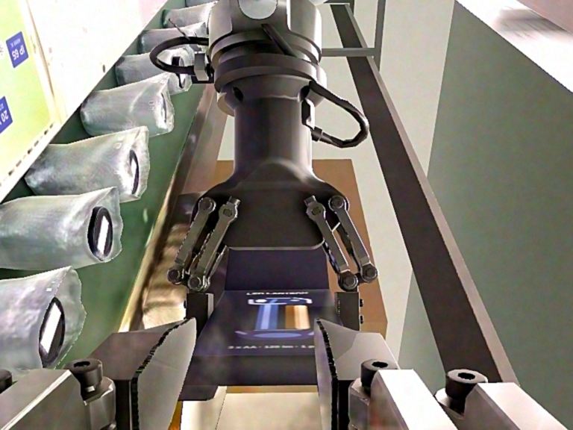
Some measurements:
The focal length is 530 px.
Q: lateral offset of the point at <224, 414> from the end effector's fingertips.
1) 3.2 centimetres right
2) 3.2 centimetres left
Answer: 2
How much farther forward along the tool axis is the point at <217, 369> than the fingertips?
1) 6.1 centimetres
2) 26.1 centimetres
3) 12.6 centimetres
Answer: 1
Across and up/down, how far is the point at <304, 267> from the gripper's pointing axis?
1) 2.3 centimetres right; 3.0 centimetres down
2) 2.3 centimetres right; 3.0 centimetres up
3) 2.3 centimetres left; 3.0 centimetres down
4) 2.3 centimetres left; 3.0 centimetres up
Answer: 1
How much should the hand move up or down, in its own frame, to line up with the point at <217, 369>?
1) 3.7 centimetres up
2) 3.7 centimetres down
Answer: 2
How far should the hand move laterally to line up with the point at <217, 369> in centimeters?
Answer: 1.9 centimetres left.
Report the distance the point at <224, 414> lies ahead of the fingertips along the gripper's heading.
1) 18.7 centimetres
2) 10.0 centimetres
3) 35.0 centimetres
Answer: 1
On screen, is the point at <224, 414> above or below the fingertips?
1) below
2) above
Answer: 1
